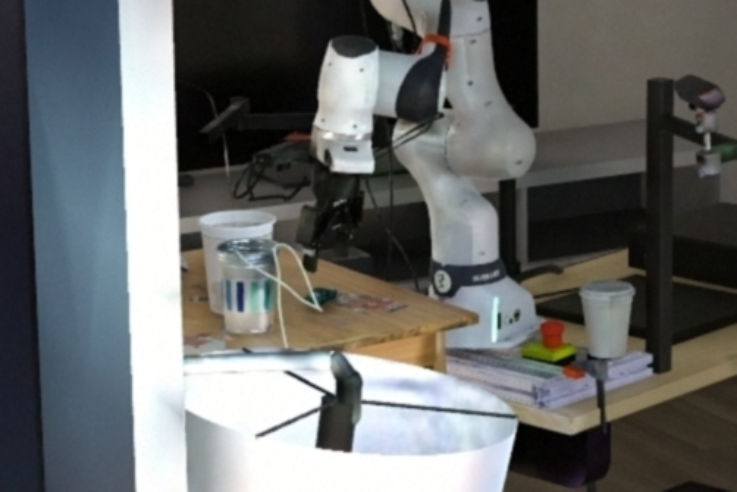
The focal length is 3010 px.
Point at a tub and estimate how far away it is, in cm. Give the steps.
Pixel: (604, 339)
Endpoints: (607, 280), (607, 358)
Size in pixels = 358 − 280 = 78 px
Physical size ≈ 13.1 cm
Distance from the camera = focal length × physical size ÷ size in pixels = 3010 × 13.1 ÷ 78 = 505.5 cm
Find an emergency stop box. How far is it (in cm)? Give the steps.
Pixel: (549, 353)
Endpoints: (546, 363), (556, 321)
Size in pixels = √((556 − 546)² + (363 − 321)²) = 43 px
Physical size ≈ 7.1 cm
Distance from the camera = focal length × physical size ÷ size in pixels = 3010 × 7.1 ÷ 43 = 497.0 cm
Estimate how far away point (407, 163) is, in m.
4.989
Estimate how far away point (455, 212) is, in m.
4.946
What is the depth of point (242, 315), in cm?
432.2
